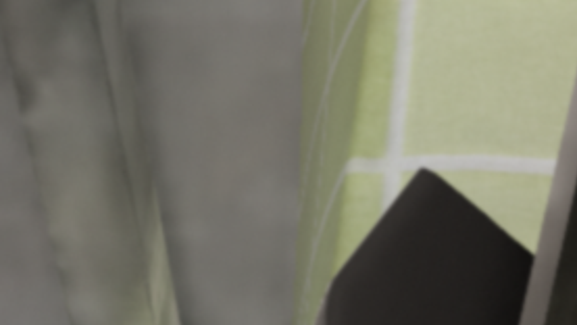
Need to know the nearer one: pixel (5,301) or pixel (517,215).
=> pixel (517,215)
What's the straight distance from pixel (286,38) over to pixel (167,59) (centimetres)?
=> 4.3 cm
I need to know if pixel (232,144) is closer than 200 cm to the camera. Answer yes or no.
=> yes
i need the depth for pixel (167,59)
In centimetres, please.
=> 103.8 cm
From where the camera is, is pixel (419,215) the more distant one compared to pixel (21,198)? Answer yes or no.
=> no
Check whether the distance from the camera to pixel (286,38) exceeds 200 cm. Answer yes or no.
=> no
